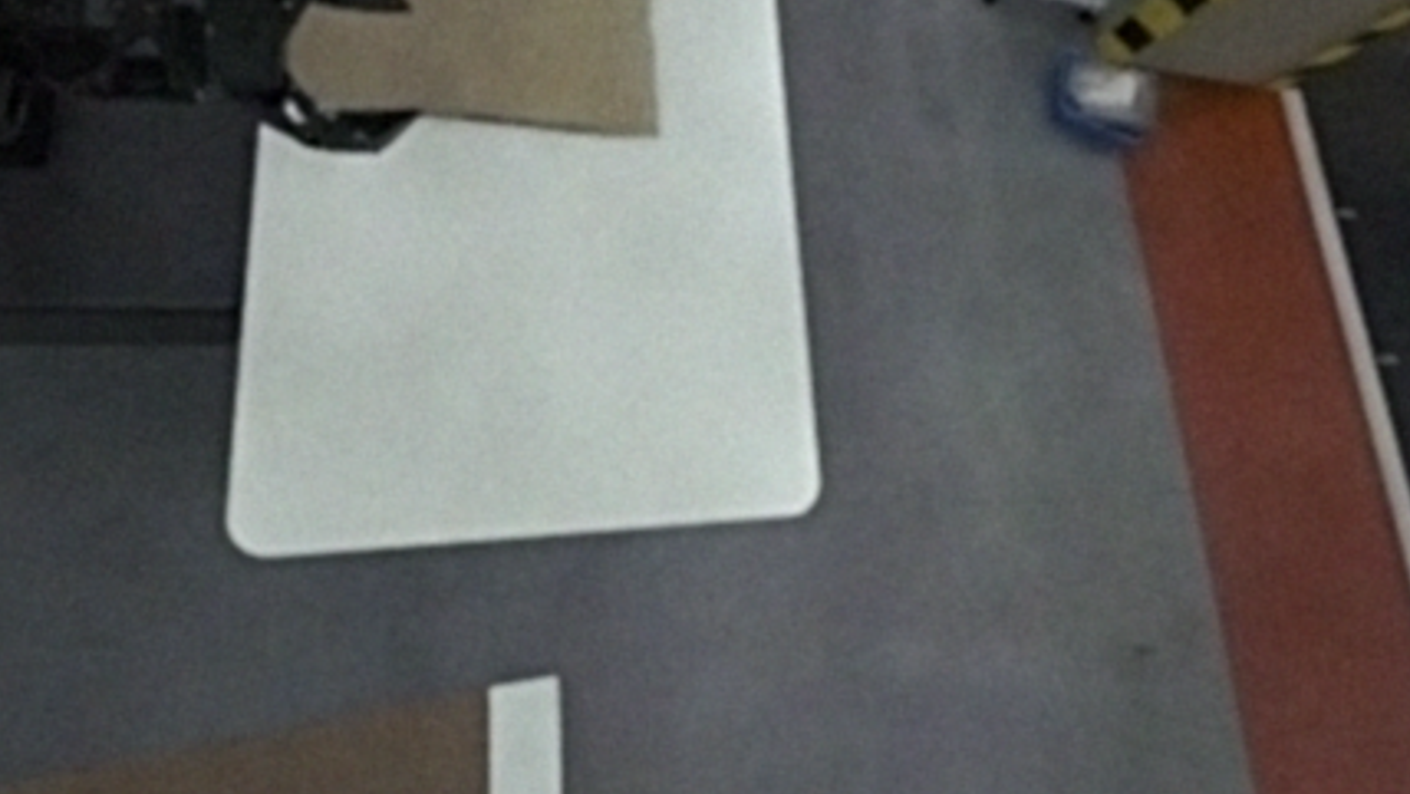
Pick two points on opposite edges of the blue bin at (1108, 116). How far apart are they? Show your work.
Physical span ≈ 32.3 cm
Edge pixels: (1051, 84), (1155, 118)
Apparent span = √((1155 - 1051)² + (118 - 84)²) = 109 px
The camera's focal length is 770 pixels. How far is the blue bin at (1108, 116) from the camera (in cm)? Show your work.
Distance = focal length × physical span / apparent span = 770 × 32.3 / 109 = 228.2 cm
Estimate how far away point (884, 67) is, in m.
2.14
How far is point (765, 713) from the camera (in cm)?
160.2
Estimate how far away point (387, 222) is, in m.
0.82
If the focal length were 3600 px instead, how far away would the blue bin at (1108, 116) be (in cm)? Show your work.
Distance = focal length × physical span / apparent span = 3600 × 32.3 / 109 = 1066.8 cm
